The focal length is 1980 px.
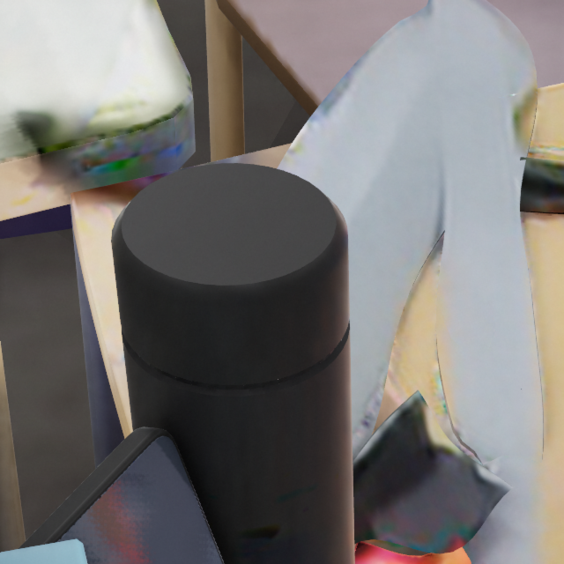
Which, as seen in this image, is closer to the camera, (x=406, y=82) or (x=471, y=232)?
(x=471, y=232)

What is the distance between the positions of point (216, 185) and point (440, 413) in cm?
29.0

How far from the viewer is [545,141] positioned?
0.934m

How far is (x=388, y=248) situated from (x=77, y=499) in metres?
0.380

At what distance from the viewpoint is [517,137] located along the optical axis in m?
0.931

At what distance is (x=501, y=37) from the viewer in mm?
985

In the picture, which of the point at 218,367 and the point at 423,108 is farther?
the point at 423,108

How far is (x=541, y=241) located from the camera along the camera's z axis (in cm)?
88.4

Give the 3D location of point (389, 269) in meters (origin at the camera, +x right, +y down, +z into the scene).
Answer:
(0.047, -0.006, 0.861)

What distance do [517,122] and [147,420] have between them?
441mm

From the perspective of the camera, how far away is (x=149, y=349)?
1.709 feet

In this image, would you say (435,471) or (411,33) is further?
(411,33)

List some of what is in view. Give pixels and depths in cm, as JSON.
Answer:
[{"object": "grey cloth", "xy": [428, 149], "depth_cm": 91.4}, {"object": "dark rag", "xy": [429, 500], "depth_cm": 74.7}]

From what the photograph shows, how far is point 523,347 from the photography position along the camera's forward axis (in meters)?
0.826

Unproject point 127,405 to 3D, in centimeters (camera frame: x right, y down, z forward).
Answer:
(-6.3, 5.1, 80.8)

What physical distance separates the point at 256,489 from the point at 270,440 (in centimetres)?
1.8

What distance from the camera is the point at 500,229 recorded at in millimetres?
882

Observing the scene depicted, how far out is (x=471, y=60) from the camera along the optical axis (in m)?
0.975
